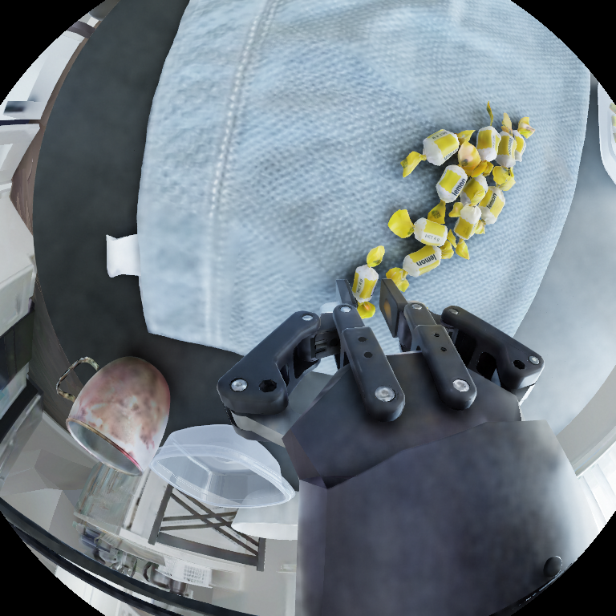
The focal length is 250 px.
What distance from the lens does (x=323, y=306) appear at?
0.13m

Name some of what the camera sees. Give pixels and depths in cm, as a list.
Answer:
- empty clear plastic container (230,463): 30.8 cm
- chair (256,561): 61.5 cm
- reddish mug (133,431): 14.9 cm
- sweet (367,285): 15.3 cm

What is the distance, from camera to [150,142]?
0.12 m

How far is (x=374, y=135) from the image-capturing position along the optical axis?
0.12 metres

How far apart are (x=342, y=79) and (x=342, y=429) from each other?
0.17 meters

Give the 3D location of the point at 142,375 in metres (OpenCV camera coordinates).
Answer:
(-0.148, 0.060, 0.188)

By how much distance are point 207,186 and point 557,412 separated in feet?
2.18

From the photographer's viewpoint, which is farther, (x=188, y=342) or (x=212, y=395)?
(x=212, y=395)

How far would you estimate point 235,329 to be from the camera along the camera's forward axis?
0.613ft

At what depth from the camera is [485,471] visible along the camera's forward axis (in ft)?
0.09

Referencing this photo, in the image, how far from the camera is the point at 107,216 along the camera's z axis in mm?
147

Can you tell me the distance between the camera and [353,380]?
82 millimetres

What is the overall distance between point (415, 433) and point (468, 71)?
0.21 metres

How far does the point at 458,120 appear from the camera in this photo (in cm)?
11.2

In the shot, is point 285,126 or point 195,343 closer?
point 285,126

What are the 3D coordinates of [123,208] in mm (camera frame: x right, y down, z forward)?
(-138, -75, 145)

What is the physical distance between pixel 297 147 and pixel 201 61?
3.54 inches
